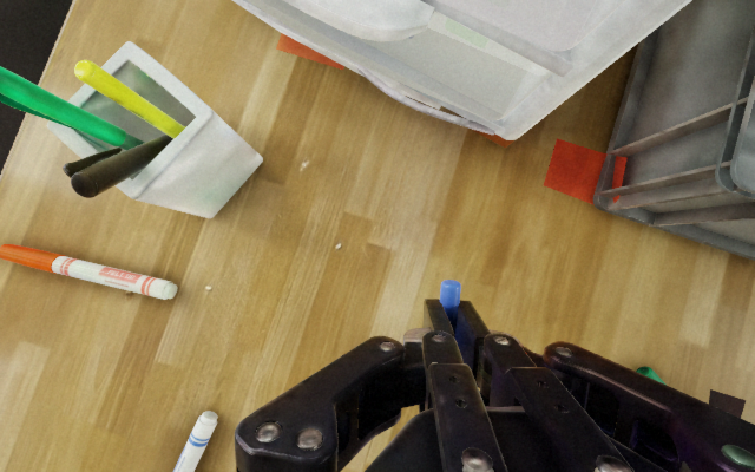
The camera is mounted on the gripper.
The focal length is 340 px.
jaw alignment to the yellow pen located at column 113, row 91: Left: 15.3 cm, up: 10.6 cm
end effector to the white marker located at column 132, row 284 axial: 9.2 cm
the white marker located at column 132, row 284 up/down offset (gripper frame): Down: 2.0 cm
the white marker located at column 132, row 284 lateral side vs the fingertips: Left
